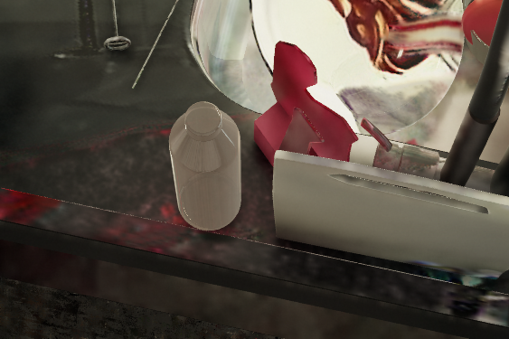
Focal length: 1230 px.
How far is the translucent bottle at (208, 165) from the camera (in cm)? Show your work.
Physical span ≈ 5.0 cm
Edge pixels: (171, 166), (240, 165)
Span in pixels = √((240 − 171)² + (166 − 165)²) = 69 px
Distance = focal length × physical span ÷ span in pixels = 1230 × 5.0 ÷ 69 = 89.1 cm
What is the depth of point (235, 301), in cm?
114.4
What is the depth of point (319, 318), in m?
1.140
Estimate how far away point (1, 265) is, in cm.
115.0
